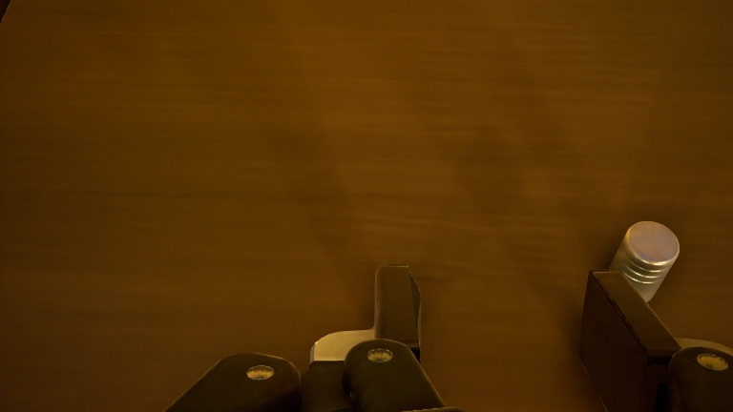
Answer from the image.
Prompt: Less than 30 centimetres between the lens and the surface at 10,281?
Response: Yes.

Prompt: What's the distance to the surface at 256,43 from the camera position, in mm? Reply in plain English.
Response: The estimated depth of the surface at 256,43 from the camera is 232 millimetres.

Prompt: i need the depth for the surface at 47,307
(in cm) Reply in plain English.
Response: The surface at 47,307 is at a depth of 17.8 centimetres.

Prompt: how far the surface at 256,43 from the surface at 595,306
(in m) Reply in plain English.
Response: A string stretched from the surface at 256,43 to the surface at 595,306 would measure 0.127 metres.

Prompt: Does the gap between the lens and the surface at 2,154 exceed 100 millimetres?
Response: Yes.

